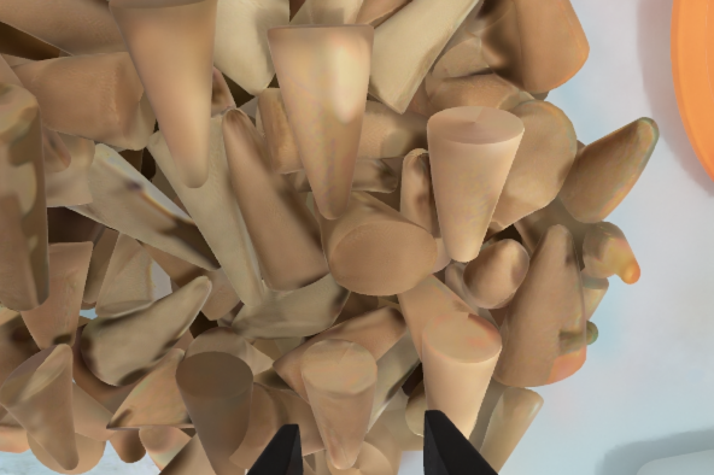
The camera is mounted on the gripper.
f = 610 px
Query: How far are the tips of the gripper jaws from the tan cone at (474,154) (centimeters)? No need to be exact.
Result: approximately 6 cm
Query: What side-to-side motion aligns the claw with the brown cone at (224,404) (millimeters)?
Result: 29 mm to the left
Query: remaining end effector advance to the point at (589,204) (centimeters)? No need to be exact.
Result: approximately 4 cm
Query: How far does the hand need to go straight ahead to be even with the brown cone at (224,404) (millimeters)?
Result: approximately 18 mm
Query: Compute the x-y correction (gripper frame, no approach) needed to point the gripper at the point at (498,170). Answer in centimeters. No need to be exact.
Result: 2 cm to the right, then 5 cm up
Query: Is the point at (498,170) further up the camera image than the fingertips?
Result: yes
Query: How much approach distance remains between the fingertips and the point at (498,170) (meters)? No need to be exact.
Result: approximately 0.02 m
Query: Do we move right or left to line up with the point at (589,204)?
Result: right
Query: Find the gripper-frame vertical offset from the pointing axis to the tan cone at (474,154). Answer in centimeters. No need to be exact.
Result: 5 cm up
